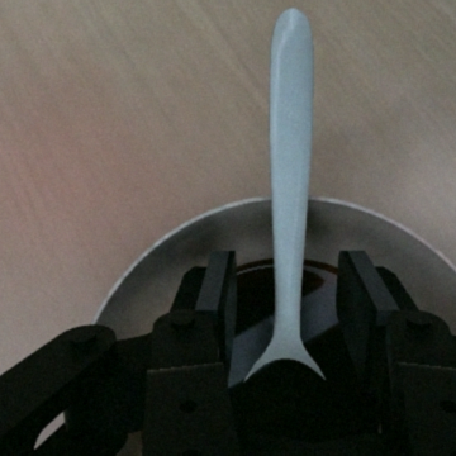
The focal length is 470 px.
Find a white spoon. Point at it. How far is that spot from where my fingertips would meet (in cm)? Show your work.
Where the fingertips would meet: at (288, 289), depth: about 13.5 cm
White spoon: at (293, 180), depth: about 13.0 cm
Forward = object depth - fingertip depth = 13.0 - 13.5 = -0.5 cm
Right of the fingertips: about 0.1 cm
Down from the fingertips: about -3.1 cm
Distance = sqrt(forward^2 + right^2 + down^2) = sqrt((-0.5)^2 + 0.1^2 + (-3.1)^2) = 3.1 cm
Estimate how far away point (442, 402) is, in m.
0.067
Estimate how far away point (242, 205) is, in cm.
13.6
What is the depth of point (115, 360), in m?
0.090
